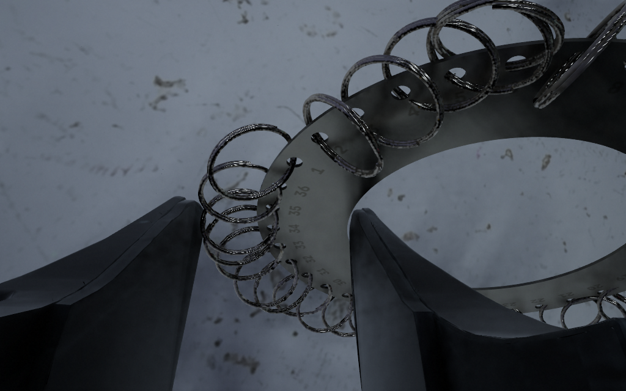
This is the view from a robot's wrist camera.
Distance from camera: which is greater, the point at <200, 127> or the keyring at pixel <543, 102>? That would be the point at <200, 127>.
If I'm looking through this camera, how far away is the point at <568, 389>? Roughly 1.7 inches from the viewpoint.
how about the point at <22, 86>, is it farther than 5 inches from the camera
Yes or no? yes
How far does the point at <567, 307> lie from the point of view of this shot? The point at <567, 307> sits about 7.6 inches away.
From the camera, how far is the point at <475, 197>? It's roughly 10.7 inches from the lens.
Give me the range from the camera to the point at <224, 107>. Depth: 9.9 inches.
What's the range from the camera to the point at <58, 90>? That's 9.3 inches.
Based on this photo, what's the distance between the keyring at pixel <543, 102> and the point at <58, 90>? Approximately 8.6 inches.
